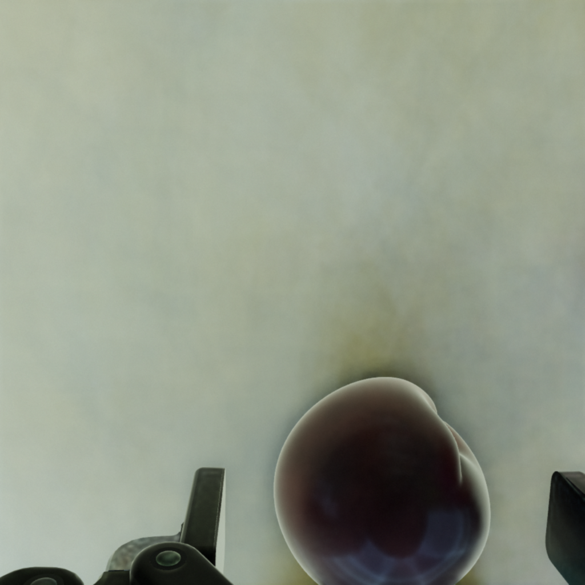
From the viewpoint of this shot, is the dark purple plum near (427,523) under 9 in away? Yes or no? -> yes
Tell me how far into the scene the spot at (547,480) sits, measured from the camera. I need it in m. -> about 0.203 m
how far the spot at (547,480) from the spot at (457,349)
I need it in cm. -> about 5.0 cm
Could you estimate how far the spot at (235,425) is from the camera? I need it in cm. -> about 19.5 cm
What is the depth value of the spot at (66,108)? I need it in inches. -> about 7.0 in
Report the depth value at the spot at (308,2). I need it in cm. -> about 17.8 cm
